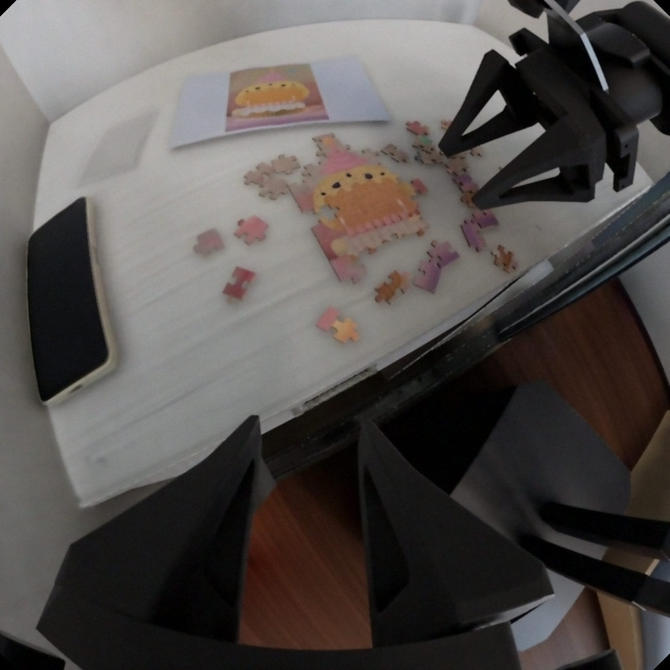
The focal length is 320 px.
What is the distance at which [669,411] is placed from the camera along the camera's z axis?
0.903m

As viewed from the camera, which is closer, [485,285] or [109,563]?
[109,563]

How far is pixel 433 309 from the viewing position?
0.200 m

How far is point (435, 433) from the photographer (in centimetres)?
85.9

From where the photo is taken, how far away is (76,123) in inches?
9.92

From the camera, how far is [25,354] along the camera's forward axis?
0.156 m

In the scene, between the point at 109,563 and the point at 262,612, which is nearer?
the point at 109,563

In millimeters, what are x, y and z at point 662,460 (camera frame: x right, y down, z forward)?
(1314, 503, 716)

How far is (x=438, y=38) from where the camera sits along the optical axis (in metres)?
0.355

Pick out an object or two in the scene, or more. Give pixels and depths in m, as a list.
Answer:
- black smartphone (69, 303): 0.172 m

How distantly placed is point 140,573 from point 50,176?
0.410 m

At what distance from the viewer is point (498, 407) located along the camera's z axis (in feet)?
2.193

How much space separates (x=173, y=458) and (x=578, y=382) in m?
1.265

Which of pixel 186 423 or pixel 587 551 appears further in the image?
pixel 587 551

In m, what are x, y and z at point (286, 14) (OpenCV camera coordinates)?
(-0.075, -0.493, 0.307)

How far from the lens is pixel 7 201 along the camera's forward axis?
16.1 cm

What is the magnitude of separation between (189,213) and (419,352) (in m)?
0.477

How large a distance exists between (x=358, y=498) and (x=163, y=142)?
87.5 cm
